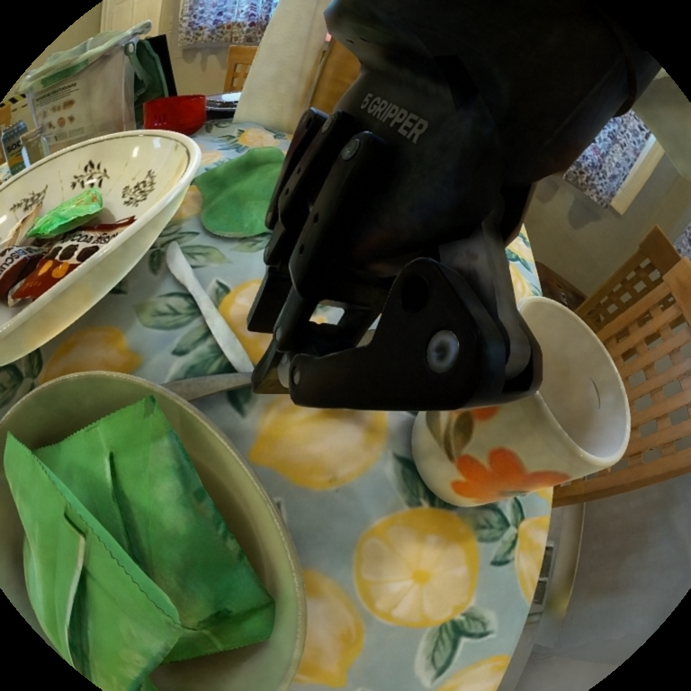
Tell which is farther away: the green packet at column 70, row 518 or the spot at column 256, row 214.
the spot at column 256, row 214
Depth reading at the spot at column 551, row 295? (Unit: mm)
approximately 905 mm
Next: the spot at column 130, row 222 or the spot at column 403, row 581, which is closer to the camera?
the spot at column 403, row 581
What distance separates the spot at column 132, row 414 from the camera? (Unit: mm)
approximately 75 mm
